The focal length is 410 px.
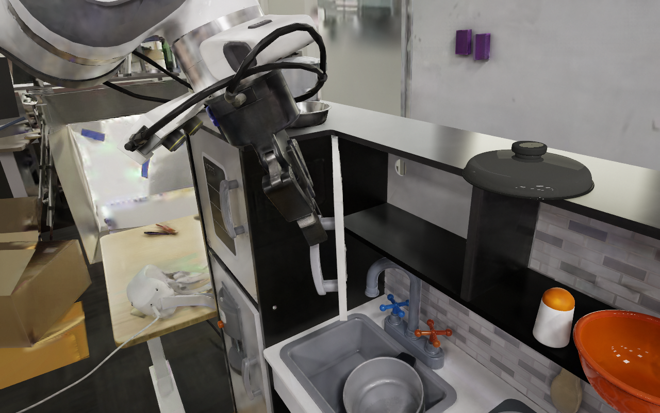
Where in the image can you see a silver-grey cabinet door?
[247, 400]

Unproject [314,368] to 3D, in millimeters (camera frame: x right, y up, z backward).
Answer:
(-29, -298, -764)

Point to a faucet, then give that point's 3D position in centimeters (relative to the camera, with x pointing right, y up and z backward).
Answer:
(413, 303), at (13.7, -15.9, -68.2)

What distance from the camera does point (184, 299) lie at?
3.572 ft

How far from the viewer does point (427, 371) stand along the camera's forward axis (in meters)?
0.667

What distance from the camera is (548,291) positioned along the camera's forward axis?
0.418m

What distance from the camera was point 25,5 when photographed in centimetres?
25.8

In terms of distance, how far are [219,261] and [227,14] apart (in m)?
0.631

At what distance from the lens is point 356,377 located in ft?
2.245

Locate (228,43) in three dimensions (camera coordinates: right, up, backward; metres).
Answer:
(-0.077, 0.125, -0.316)

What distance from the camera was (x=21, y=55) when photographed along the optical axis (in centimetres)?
34.1

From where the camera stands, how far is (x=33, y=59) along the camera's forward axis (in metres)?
0.336

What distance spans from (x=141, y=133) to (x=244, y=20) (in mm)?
129

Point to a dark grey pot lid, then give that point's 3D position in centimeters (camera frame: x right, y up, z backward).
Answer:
(548,179), at (19.4, 2.4, -36.8)

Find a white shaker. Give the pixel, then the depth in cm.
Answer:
(551, 327), 41.5 cm

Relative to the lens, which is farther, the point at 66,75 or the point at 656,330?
the point at 656,330

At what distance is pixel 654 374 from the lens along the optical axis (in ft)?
1.234

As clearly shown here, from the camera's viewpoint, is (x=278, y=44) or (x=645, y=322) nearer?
(x=278, y=44)

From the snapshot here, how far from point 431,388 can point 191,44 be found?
0.593m

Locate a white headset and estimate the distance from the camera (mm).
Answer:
(151, 287), 1037 mm

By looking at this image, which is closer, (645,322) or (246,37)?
(246,37)

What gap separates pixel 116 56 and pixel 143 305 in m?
0.864
